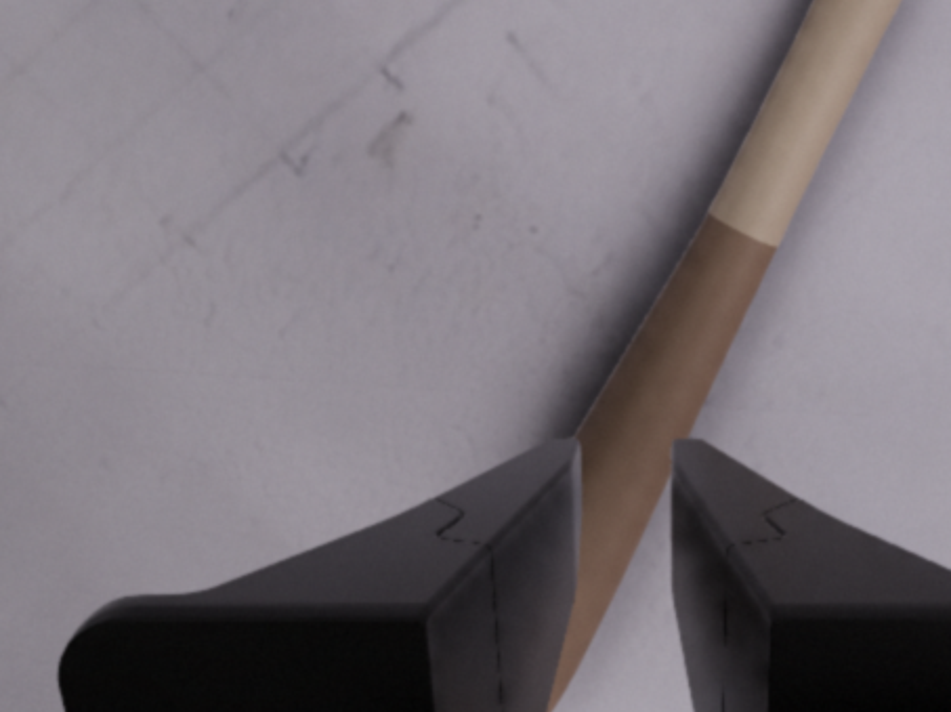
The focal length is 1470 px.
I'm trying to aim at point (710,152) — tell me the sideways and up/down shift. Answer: 1.3 cm right, 0.5 cm up.
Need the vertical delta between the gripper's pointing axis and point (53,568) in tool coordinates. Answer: 7.1 cm down.
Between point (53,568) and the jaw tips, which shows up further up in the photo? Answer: The jaw tips.
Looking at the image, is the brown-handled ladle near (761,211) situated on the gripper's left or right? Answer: Right.
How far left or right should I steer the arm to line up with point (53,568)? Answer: 11.4 cm left.
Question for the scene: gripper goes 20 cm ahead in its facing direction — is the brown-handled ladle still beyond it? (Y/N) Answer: N.
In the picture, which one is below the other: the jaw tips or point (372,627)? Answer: Point (372,627).
